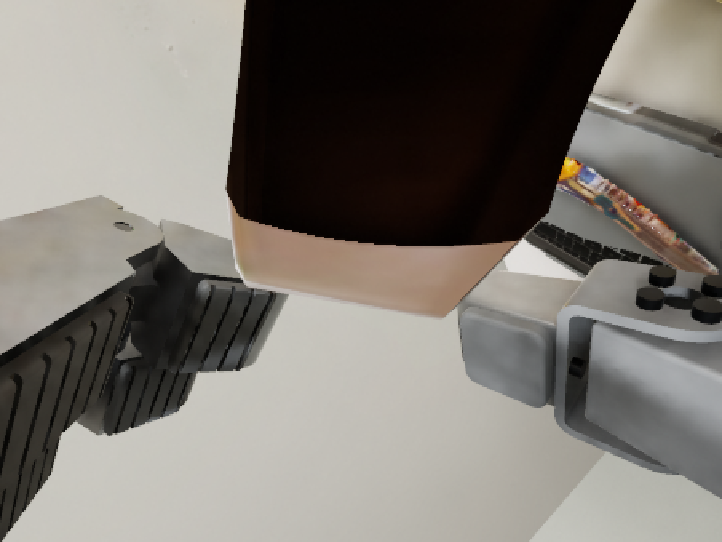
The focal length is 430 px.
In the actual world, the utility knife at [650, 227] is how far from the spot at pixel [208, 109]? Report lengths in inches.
About 14.4 inches apart.

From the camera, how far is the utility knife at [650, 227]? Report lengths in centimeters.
The depth is 32.3 centimeters.

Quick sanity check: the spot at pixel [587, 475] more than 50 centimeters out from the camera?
yes

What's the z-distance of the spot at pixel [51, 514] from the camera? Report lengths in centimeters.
It's 41.5 centimeters away.

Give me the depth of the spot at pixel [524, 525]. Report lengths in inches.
The spot at pixel [524, 525] sits about 39.4 inches away.

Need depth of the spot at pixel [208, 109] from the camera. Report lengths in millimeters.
It's roughly 361 millimeters from the lens.

